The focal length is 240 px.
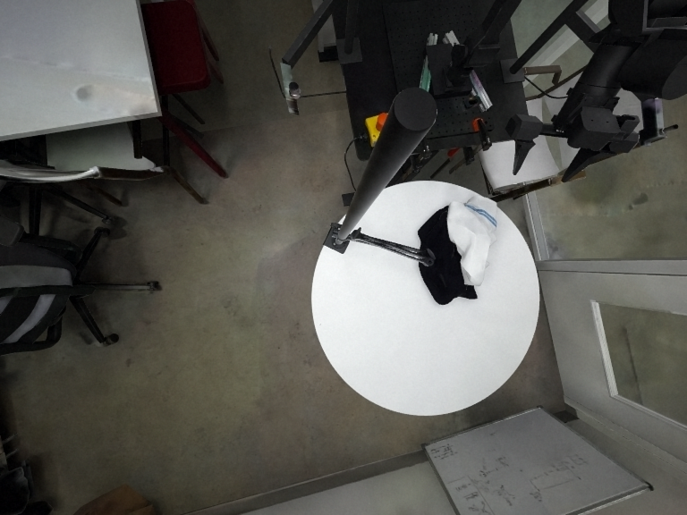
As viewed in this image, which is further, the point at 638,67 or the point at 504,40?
the point at 504,40

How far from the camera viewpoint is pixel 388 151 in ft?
0.55

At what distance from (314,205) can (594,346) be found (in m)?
1.91

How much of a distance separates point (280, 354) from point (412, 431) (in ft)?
3.38

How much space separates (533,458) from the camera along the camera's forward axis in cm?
137.6

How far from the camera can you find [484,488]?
128.8 cm

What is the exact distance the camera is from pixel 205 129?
1559 mm

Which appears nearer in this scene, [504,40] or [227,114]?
[504,40]

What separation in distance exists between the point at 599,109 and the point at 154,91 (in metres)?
1.23

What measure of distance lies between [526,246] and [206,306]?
173.9 cm

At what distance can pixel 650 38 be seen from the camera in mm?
306

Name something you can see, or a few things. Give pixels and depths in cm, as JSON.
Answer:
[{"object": "desk chair", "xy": [41, 292], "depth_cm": 101.2}, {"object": "white cloth", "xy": [469, 239], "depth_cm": 81.0}, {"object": "black stand", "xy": [403, 122], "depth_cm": 13.8}]

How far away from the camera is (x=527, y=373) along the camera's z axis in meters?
1.70

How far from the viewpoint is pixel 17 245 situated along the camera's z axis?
107.8 centimetres

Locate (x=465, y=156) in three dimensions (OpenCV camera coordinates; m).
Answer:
(0.444, -0.369, 0.880)

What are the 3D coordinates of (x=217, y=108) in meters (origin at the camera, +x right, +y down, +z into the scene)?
(-0.813, -0.963, 1.567)

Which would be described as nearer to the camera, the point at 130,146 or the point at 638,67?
the point at 638,67

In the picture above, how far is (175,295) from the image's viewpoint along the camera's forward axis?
5.016 feet
